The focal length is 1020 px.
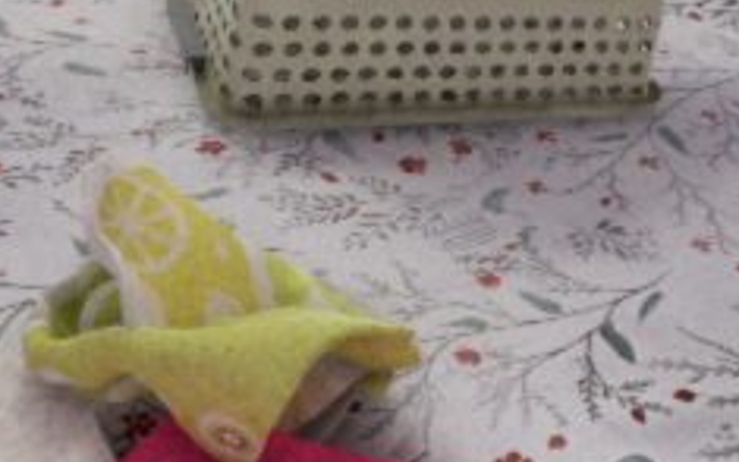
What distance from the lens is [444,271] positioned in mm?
485

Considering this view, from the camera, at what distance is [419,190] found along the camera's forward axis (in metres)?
0.534

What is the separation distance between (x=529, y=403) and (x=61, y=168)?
250 millimetres

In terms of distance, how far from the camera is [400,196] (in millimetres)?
527

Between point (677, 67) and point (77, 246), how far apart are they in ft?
1.404

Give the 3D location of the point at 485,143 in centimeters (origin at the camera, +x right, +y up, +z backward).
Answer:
(6.7, 5.0, -57.9)

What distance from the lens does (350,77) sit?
1.833 feet

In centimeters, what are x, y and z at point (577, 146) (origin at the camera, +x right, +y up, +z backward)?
(12.2, 5.0, -59.1)

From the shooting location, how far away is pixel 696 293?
1.636 feet

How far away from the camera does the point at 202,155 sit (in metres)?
0.530

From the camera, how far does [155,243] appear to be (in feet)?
1.241

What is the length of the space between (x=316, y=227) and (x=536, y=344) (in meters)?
0.120

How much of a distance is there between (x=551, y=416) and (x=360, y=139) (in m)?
0.205

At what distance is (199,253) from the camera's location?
38.0 cm

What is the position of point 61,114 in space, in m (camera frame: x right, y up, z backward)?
(-0.157, 0.060, -0.541)

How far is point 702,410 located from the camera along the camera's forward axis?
437 millimetres

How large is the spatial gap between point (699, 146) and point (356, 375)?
32.4 cm
